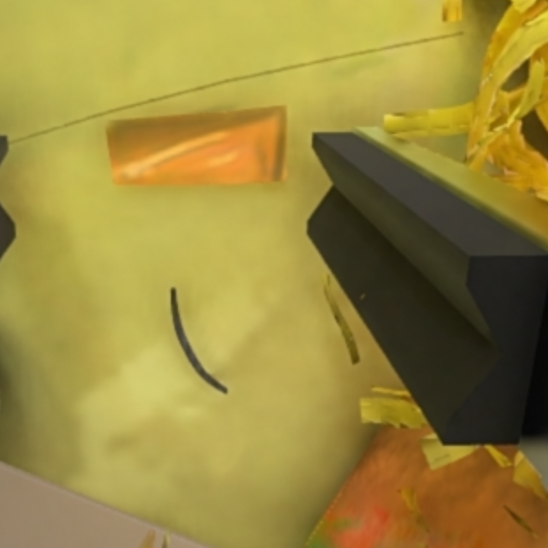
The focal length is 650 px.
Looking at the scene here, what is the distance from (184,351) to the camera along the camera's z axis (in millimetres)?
157

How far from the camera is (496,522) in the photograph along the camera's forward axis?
0.426 ft

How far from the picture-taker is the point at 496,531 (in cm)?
12.9

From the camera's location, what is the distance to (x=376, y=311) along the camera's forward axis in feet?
0.296

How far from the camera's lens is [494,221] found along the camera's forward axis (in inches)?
2.86

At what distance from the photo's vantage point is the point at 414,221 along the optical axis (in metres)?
0.075

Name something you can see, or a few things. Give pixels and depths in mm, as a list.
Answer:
- small orange block (143,161): 138 mm
- shredded paper tuft (527,37): 101 mm

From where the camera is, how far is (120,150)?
136mm
